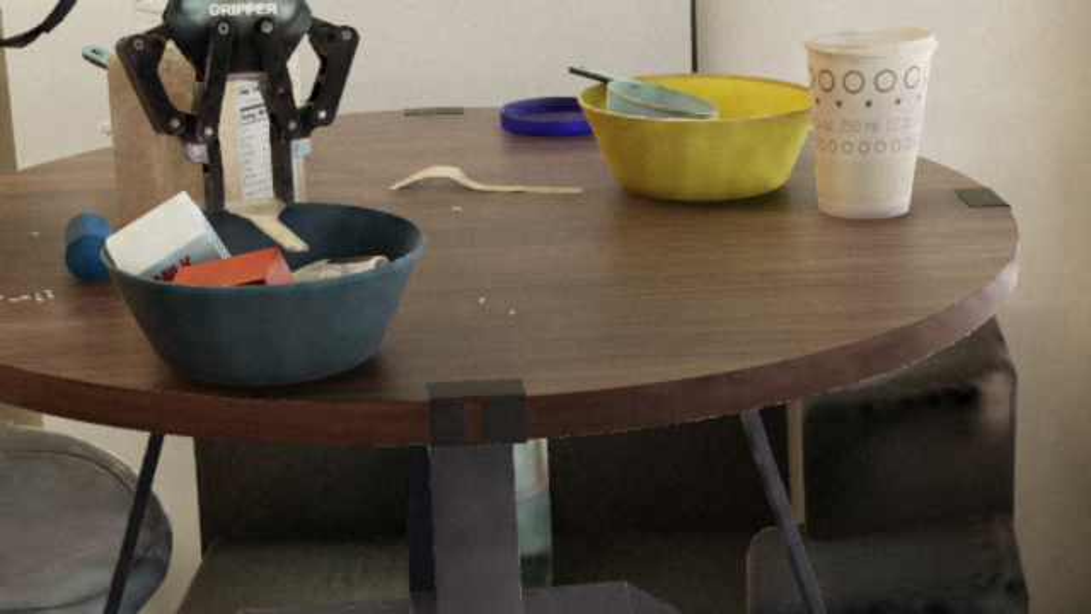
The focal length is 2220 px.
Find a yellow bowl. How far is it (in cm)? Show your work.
Position in the image: (710, 154)
Opposite edges: (595, 137), (806, 137)
Size in pixels = 806 − 595 = 211 px
Actual size ≈ 14.8 cm
Distance = focal length × actual size ÷ size in pixels = 2220 × 14.8 ÷ 211 = 155.7 cm
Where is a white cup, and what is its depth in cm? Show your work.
Position in the image: (888, 79)
Opposite edges: (870, 27), (870, 217)
Size in pixels = 217 − 27 = 190 px
Actual size ≈ 13.7 cm
Distance = focal length × actual size ÷ size in pixels = 2220 × 13.7 ÷ 190 = 160.1 cm
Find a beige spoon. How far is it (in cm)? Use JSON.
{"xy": [251, 212], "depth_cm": 126.0}
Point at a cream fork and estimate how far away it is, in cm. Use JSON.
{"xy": [454, 173], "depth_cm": 160.7}
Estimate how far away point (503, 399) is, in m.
1.161
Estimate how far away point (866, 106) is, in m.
1.472
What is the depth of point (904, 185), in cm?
150.2
